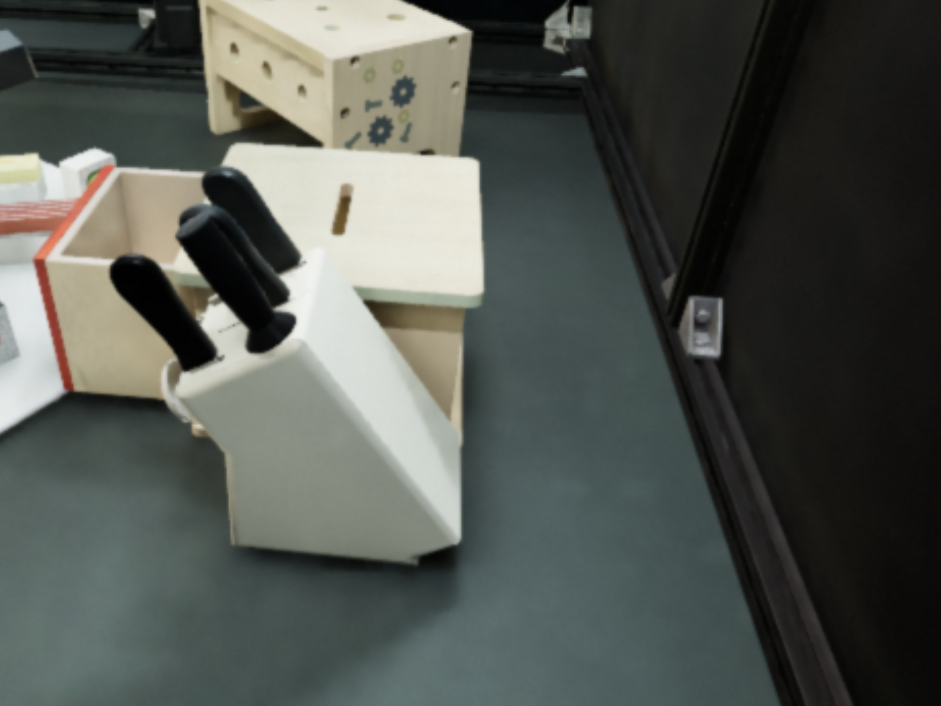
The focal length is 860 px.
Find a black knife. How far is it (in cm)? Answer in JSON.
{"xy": [178, 327], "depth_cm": 34.8}
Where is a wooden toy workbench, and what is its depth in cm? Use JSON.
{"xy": [313, 52], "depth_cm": 61.7}
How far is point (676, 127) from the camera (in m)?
0.645
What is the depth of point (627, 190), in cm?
69.4
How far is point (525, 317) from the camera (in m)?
0.585
